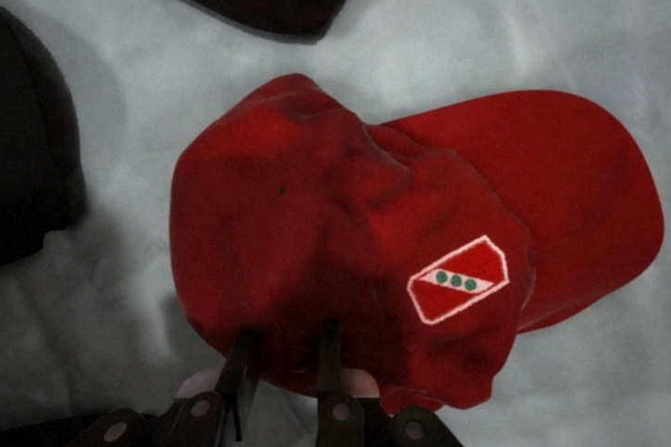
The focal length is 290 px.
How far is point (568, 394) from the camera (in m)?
0.228
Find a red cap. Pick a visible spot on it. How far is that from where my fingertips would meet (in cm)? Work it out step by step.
Where the fingertips would meet: at (294, 333), depth ≈ 12.7 cm
Red cap: at (493, 237), depth ≈ 15.1 cm
Forward = object depth - fingertip depth = 15.1 - 12.7 = 2.4 cm
Right of the fingertips ≈ 9.9 cm
Down from the fingertips ≈ -3.8 cm
Straight-line distance = sqrt(forward^2 + right^2 + down^2) = sqrt(2.4^2 + 9.9^2 + (-3.8)^2) = 10.9 cm
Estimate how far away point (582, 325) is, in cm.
21.8
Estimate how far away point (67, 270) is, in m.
0.186
